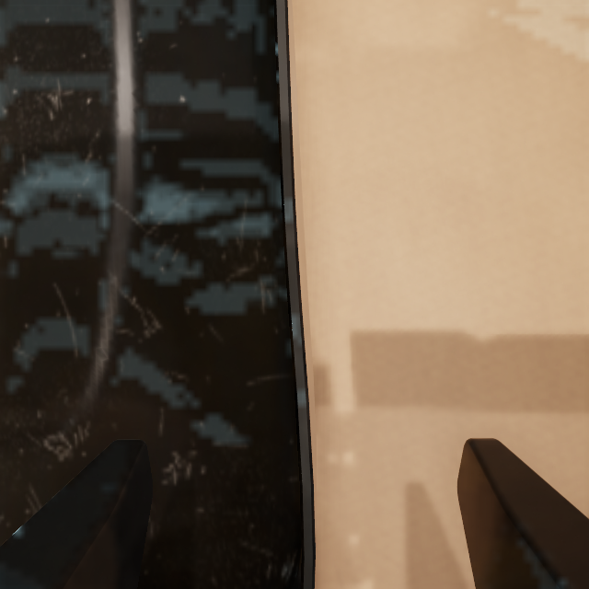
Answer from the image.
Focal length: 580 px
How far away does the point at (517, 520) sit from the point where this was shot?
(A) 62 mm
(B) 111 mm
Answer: A
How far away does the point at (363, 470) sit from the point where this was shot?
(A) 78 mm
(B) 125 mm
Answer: B
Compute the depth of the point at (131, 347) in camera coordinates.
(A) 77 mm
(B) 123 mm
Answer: B
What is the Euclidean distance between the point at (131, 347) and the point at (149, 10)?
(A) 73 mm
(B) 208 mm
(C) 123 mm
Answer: A
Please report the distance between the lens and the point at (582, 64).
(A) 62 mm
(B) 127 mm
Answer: B
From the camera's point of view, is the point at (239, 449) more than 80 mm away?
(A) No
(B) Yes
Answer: B
